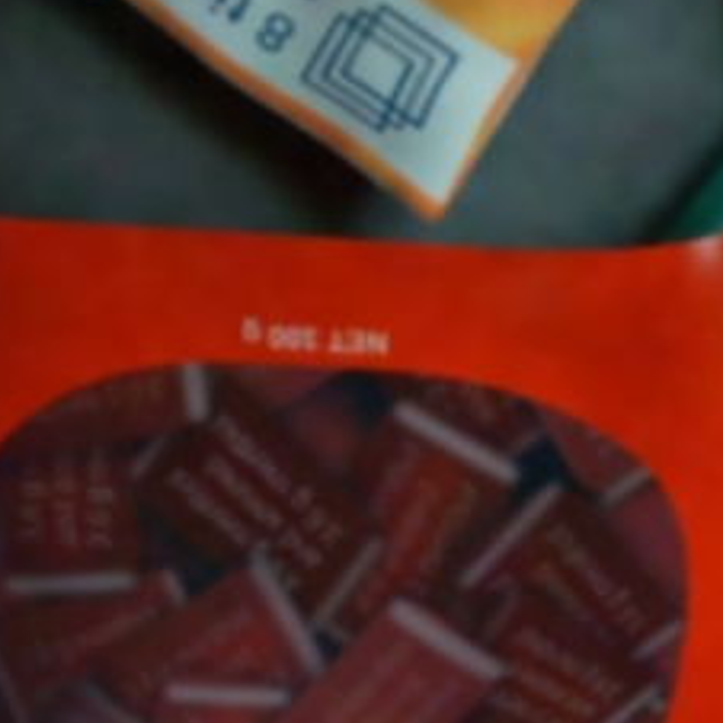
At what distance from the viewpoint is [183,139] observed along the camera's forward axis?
0.669 ft

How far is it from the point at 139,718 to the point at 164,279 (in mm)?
45

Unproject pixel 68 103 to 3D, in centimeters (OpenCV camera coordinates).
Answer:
(-3.1, -2.8, 20.2)

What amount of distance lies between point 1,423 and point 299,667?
0.04 meters

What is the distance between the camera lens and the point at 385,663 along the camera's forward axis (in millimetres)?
186

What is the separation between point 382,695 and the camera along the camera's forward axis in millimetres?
187

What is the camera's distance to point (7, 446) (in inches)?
7.41

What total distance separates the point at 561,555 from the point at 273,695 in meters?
0.03

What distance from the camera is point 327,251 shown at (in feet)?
0.60

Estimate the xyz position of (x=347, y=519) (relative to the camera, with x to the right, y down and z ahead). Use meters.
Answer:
(-0.001, 0.015, 0.184)

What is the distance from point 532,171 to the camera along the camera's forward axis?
8.11 inches

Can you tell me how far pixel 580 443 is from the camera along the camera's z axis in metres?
0.18

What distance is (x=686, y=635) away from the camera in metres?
0.19

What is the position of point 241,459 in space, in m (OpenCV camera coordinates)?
(-0.012, 0.010, 0.185)

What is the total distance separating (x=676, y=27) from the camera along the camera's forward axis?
20.0 cm
